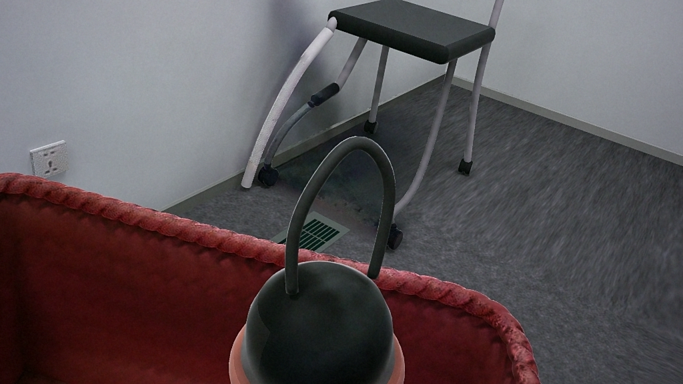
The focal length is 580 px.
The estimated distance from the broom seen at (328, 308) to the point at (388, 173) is 0.02 metres.
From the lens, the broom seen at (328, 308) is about 0.08 metres away.
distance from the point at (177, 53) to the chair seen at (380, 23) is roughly 0.67 metres
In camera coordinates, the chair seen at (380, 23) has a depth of 1.89 metres.
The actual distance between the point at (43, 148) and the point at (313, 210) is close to 0.92 metres.
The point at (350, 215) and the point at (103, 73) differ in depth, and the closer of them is the point at (103, 73).
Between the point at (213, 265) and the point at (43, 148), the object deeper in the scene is the point at (43, 148).
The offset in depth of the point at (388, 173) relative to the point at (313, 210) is -1.96 metres.
